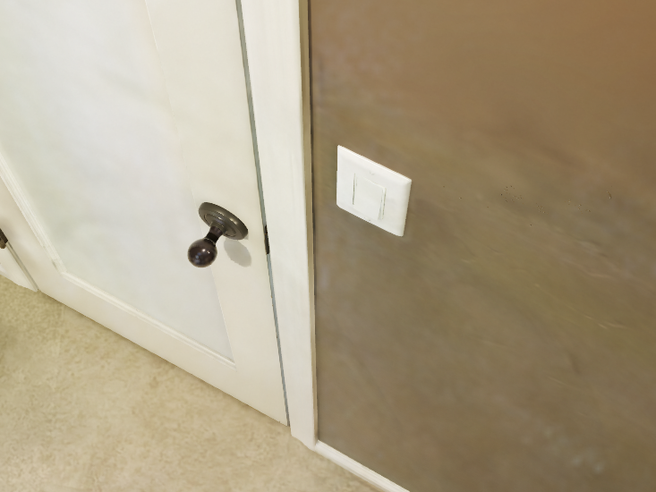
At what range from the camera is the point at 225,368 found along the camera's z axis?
77.33 inches

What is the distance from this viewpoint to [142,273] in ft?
5.758

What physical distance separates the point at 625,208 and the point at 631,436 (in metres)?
0.464

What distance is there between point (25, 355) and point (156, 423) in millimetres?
314

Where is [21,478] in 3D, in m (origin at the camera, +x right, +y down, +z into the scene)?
(-0.602, 0.458, 2.070)

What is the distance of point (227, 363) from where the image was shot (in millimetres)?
1945

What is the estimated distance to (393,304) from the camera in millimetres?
1255

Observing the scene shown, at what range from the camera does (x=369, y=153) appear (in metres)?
0.974

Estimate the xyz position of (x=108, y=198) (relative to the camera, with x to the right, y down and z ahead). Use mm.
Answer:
(-311, -68, 1513)

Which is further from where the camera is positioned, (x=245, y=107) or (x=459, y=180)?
(x=245, y=107)

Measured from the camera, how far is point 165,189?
1367 mm

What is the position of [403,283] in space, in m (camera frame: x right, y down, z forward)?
(0.081, 0.041, 1.186)

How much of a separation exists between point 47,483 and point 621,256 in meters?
1.476

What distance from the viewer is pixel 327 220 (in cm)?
114.8

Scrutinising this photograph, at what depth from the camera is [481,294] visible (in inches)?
43.61

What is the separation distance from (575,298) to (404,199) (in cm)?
18.0

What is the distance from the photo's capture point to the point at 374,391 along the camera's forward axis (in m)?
1.587

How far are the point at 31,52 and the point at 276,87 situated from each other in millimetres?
406

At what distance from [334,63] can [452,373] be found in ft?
1.915
